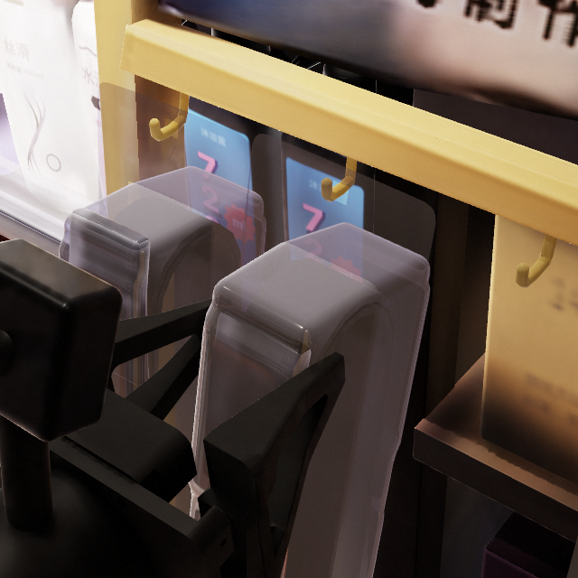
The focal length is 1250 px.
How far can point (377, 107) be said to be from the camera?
0.462m

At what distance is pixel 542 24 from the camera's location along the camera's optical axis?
1.461 feet

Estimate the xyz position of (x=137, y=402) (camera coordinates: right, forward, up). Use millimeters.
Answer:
(-55, 456, -41)

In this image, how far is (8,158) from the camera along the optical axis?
0.952 m

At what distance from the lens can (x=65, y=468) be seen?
38.2 cm

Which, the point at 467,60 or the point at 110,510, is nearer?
the point at 110,510

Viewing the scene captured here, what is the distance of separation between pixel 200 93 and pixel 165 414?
0.132m

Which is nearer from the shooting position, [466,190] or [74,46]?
[466,190]

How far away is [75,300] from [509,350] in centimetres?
39.6

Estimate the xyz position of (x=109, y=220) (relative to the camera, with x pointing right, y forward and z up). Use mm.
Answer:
(-73, 509, 28)

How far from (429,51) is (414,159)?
4.5 cm

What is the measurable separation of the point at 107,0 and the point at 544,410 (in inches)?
12.88

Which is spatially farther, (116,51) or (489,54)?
(116,51)

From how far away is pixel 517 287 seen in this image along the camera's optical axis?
25.36 inches

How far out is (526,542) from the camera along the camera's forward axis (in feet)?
2.463

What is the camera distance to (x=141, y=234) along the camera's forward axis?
503 millimetres

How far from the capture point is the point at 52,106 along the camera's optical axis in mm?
856
